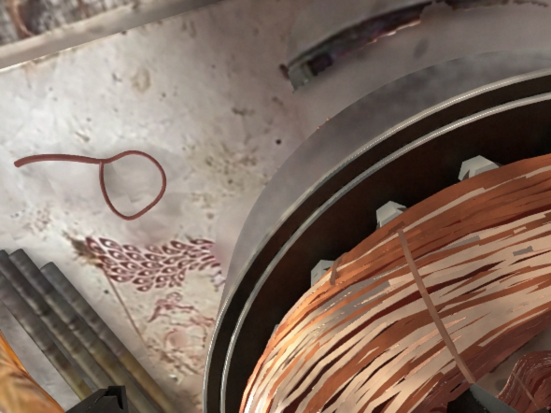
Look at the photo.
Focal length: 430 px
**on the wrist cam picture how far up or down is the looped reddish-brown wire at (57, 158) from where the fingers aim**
Up 4.3 cm

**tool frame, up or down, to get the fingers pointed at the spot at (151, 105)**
Up

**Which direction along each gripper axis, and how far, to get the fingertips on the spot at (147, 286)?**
Left 4.4 cm, up 0.0 cm, forward 4.7 cm

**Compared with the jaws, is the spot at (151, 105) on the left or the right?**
Left

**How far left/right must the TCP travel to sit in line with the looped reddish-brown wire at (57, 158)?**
Left 6.2 cm

